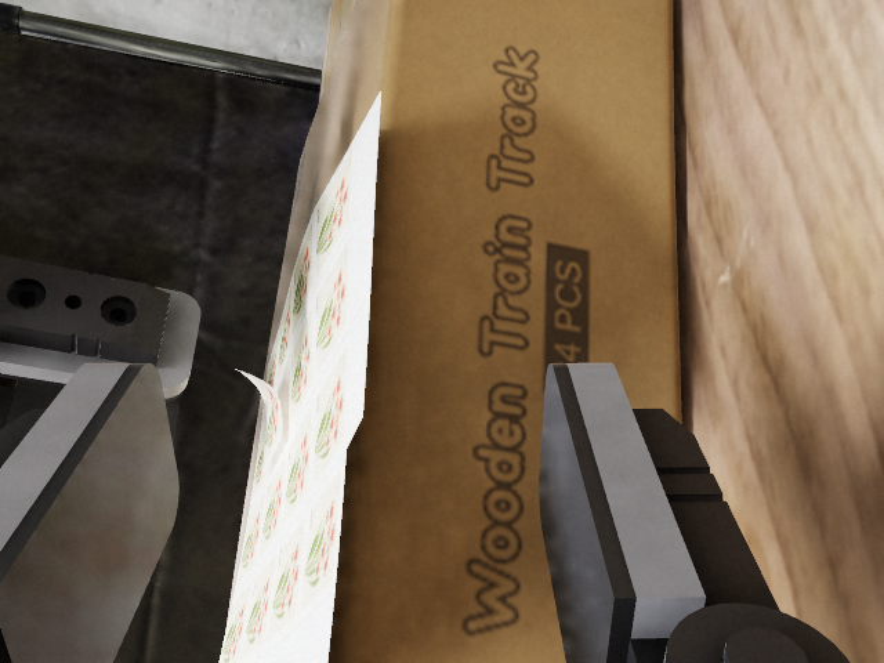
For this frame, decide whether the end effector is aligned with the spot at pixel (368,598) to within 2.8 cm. no
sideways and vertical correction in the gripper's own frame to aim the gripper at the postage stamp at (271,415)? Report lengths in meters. Shift 0.031 m left and 0.055 m down.
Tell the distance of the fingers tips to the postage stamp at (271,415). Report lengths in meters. About 0.112 m.
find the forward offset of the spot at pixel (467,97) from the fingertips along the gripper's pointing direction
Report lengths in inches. It's 4.0 in.
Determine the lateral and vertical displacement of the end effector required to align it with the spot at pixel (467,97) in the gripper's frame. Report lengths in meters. The in-plane displacement from the gripper axis to the spot at pixel (467,97) amounts to 0.015 m right and 0.017 m up.
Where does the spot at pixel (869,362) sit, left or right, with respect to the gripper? Right, that's it.
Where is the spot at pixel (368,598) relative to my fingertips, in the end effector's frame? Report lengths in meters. You'd move 0.002 m left, 0.048 m down and 0.027 m forward.
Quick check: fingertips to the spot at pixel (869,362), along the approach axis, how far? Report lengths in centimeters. 3.6 cm or so.
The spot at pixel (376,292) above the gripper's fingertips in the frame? Yes.
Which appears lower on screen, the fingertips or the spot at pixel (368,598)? In the photo, the spot at pixel (368,598) appears lower than the fingertips.
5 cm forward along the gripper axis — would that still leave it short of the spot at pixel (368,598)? no
